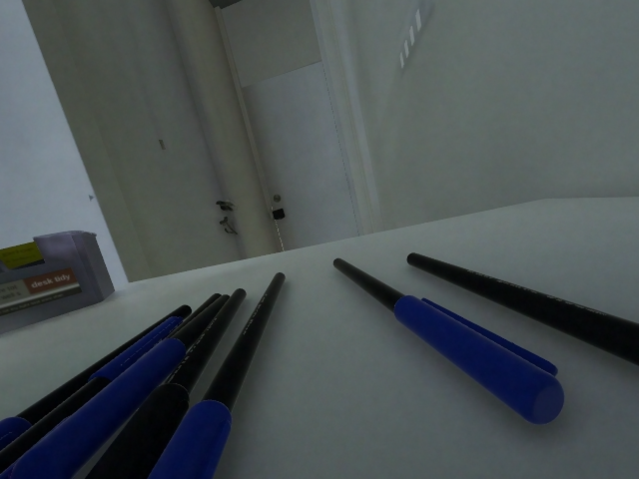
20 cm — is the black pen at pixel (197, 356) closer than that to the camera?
yes
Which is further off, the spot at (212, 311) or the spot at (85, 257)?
spot at (85, 257)
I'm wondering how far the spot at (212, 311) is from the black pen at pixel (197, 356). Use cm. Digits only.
4.4
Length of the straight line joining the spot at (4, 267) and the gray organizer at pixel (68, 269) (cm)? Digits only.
9.6
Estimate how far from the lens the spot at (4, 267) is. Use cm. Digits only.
27.1
